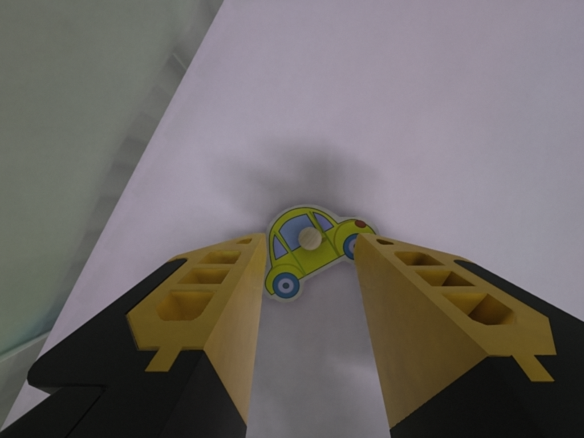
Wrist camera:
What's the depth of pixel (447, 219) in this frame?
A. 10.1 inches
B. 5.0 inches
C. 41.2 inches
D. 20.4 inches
B. 5.0 inches
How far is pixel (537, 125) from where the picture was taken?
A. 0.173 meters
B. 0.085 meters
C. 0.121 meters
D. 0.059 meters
C. 0.121 meters
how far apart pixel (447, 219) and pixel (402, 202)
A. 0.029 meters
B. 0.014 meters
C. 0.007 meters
A. 0.029 meters
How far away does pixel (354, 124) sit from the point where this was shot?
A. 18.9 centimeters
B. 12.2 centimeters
B. 12.2 centimeters
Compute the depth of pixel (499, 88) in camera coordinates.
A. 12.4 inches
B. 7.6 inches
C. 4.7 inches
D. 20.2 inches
C. 4.7 inches
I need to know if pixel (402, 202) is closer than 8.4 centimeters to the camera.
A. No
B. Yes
A. No
